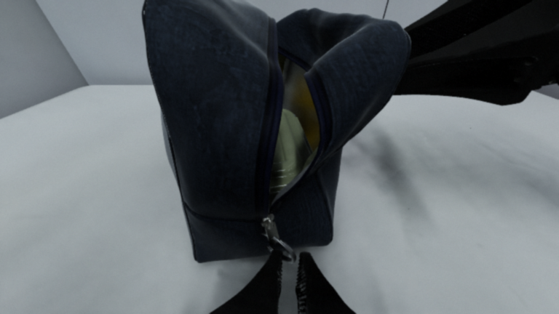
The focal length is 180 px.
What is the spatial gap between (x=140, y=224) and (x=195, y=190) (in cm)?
15.9

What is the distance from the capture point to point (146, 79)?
51.5 centimetres

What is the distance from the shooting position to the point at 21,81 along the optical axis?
1.361 ft

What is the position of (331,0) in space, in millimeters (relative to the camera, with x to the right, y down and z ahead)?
(113, -341, 396)

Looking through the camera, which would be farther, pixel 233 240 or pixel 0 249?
pixel 0 249

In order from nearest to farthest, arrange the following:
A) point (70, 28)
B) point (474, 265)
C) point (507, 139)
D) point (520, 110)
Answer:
point (474, 265)
point (507, 139)
point (520, 110)
point (70, 28)

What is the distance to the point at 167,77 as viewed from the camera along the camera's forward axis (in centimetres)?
6.3

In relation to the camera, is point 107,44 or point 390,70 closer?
point 390,70

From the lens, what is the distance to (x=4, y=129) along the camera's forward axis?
0.337 meters

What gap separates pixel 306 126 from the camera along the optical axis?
265mm

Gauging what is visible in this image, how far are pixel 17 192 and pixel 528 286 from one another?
1.710 feet

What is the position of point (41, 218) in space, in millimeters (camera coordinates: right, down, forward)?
(-254, 65, 194)

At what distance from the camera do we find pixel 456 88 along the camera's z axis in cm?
11.8

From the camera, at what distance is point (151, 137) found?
1.018 feet

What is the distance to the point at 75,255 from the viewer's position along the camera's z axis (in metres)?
0.164

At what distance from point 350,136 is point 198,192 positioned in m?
0.084

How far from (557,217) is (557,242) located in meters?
0.038
